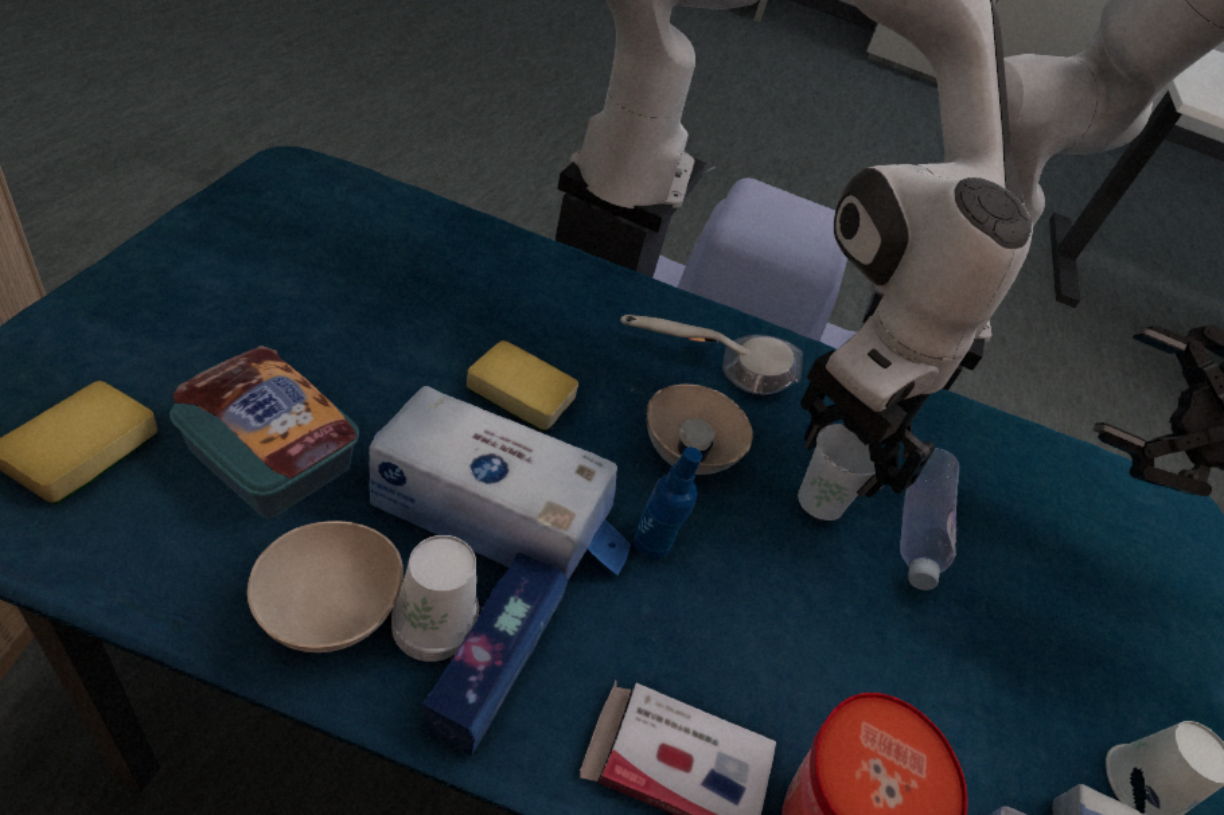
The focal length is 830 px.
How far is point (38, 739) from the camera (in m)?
1.26
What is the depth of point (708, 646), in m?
0.79
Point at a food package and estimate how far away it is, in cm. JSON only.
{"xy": [281, 396], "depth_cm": 75.9}
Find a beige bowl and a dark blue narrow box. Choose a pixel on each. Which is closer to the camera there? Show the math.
Beige bowl: at (347, 583), depth: about 73.5 cm
Dark blue narrow box: at (462, 702), depth: about 65.1 cm
Comparison: 65.1 < 73.5
Answer: dark blue narrow box
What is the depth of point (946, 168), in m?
0.75
